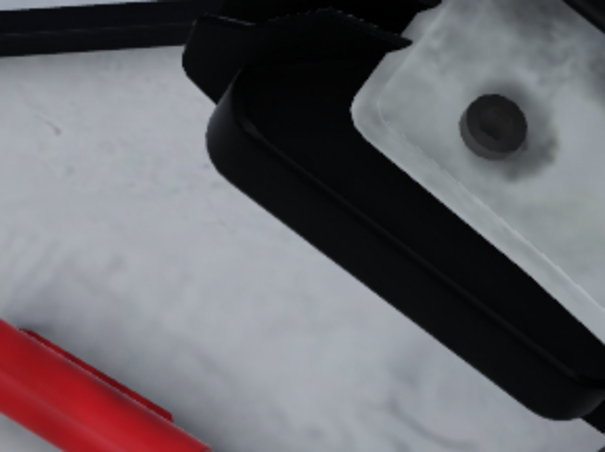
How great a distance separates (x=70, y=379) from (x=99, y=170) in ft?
0.155

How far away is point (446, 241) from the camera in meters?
0.239

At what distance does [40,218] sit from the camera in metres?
0.407

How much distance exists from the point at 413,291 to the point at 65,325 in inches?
6.21

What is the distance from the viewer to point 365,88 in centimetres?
23.0

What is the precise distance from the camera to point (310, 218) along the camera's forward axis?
0.248 metres

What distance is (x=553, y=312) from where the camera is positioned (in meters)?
0.238

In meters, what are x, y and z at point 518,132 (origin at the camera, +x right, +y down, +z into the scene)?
(0.019, -0.008, 0.226)

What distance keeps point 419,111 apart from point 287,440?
16.6cm

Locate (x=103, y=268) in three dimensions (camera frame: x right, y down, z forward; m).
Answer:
(-0.032, 0.007, 0.403)

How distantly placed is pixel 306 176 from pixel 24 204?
0.562 ft

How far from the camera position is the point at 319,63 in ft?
0.786

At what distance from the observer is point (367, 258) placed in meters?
0.247

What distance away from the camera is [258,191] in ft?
0.819
